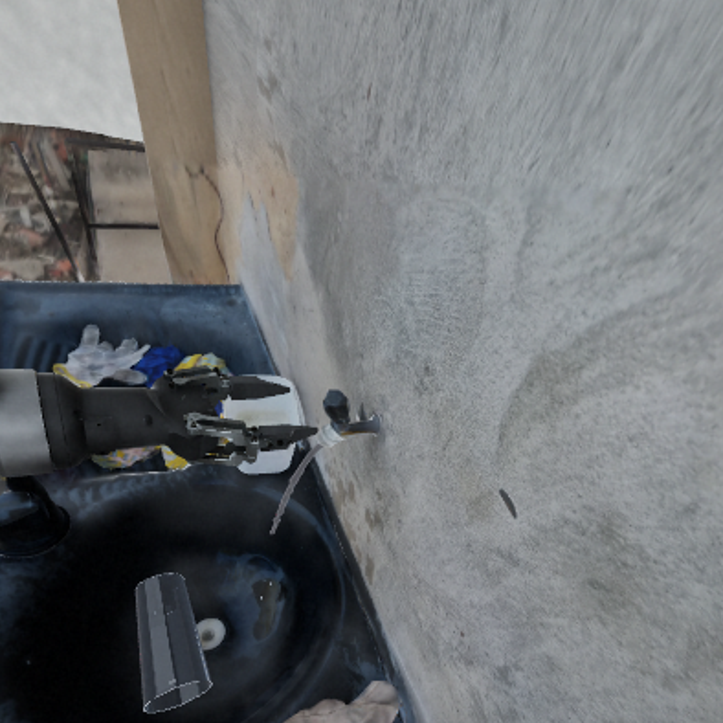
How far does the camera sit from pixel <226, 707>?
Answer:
59.1 cm.
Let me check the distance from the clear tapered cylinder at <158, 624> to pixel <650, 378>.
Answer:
78.4 cm.
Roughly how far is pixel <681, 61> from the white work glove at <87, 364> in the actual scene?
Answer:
110.2 cm.
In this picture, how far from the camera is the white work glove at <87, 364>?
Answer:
101.8 cm.
